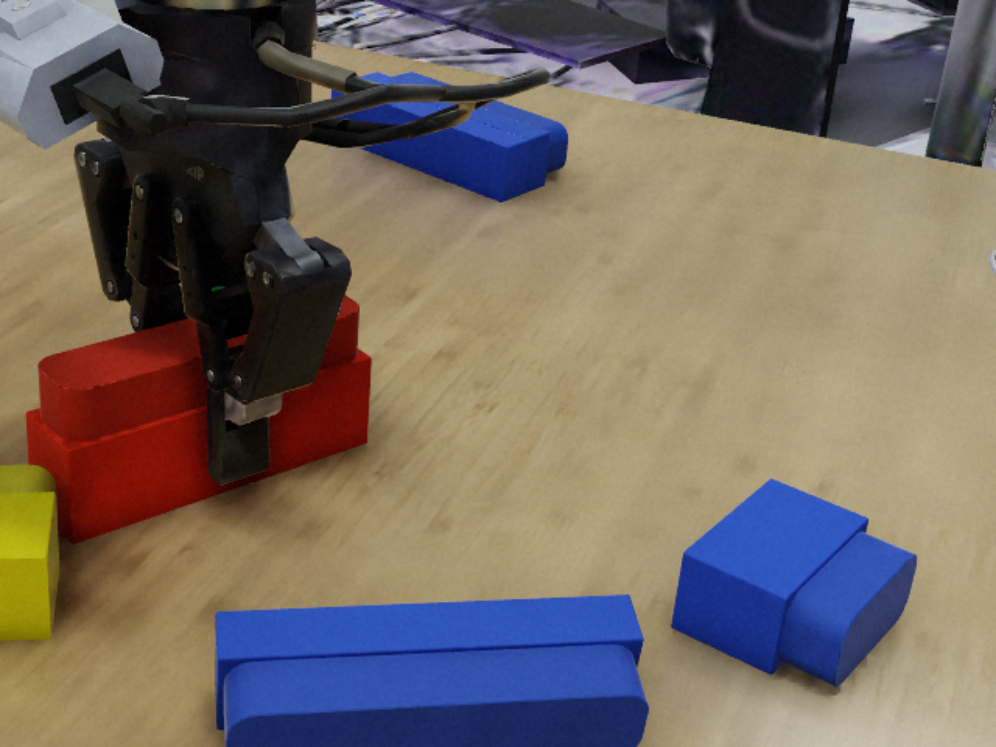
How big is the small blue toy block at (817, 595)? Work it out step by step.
Real size ≈ 7.3 cm
Opposite edges: (699, 539), (889, 630)
Size in pixels = √((889 - 699)² + (630 - 539)²) = 211 px
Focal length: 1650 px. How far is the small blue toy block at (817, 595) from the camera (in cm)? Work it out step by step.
Distance = focal length × real size / size in pixels = 1650 × 7.3 / 211 = 57.1 cm
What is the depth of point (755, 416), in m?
0.693
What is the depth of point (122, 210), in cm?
61.7
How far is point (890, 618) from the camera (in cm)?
55.8
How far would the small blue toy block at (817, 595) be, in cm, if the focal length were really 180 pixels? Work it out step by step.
Distance = focal length × real size / size in pixels = 180 × 7.3 / 211 = 6.2 cm
